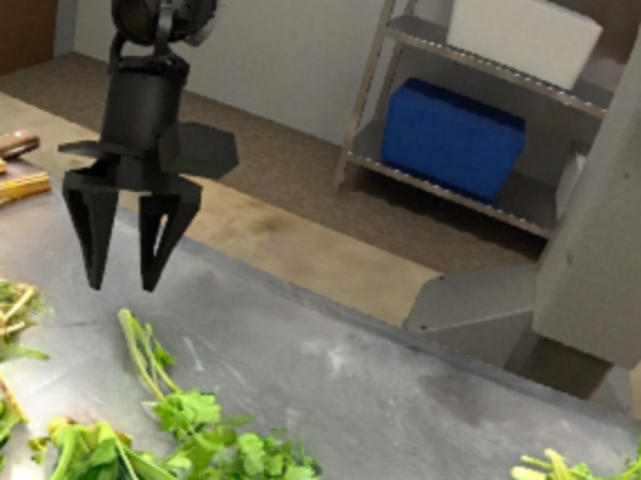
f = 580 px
Point column 510, row 56 sits deeper in the scene than point column 557, row 432, by 127.0 cm.
The small herb sprig located at column 253, row 465 lies at roughly 35.4 cm from the camera.
Of point column 490, row 32 and point column 510, row 119, the more remote from the camera is point column 510, row 119.
From the viewpoint of this photo, point column 519, row 269 is 109.0 cm away.
Looking through the camera, point column 619, row 400 is about 93.1 cm away.
The direct distance between the small herb sprig located at column 253, row 465 and point column 510, row 56 works out to 170.1 cm.
The depth of point column 188, row 320 is 48.6 cm.
